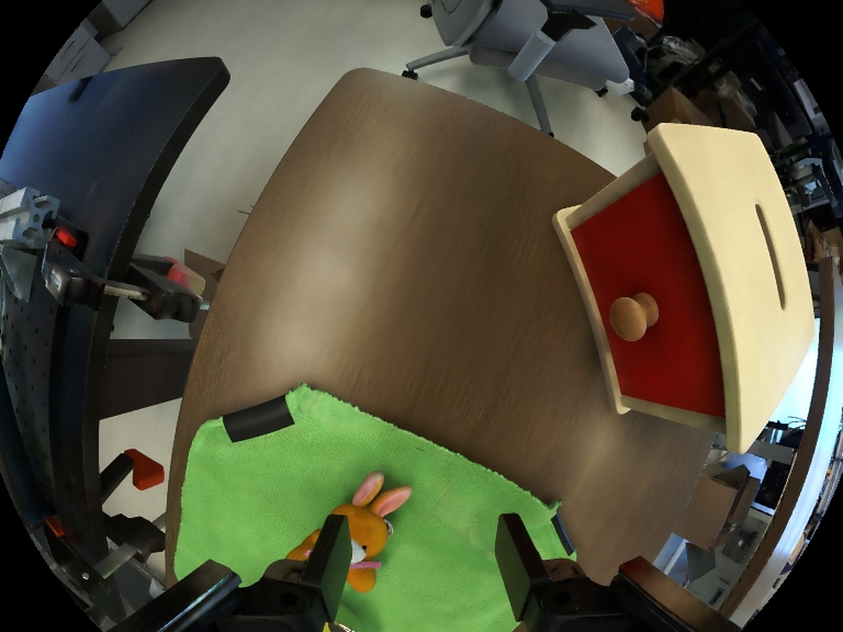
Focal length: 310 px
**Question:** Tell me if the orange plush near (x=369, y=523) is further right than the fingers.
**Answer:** No.

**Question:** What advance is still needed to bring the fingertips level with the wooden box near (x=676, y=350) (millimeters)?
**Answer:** Around 18 mm to go.

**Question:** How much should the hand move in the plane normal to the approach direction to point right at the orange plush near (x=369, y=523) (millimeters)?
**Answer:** The gripper should go 29 mm left and 29 mm down.

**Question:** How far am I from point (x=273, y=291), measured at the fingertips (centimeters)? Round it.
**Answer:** My estimate: 15 cm.

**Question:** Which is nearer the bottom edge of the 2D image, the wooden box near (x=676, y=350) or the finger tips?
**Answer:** The finger tips are nearer the bottom of the 2D image than the wooden box near (x=676, y=350).

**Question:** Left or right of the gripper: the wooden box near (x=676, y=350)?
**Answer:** Right!

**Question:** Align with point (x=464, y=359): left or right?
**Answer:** Right, no doubt.

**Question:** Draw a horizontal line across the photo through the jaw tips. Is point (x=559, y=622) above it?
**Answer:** No.

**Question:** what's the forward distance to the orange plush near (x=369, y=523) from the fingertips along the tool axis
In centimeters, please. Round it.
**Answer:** Close to 4 cm.

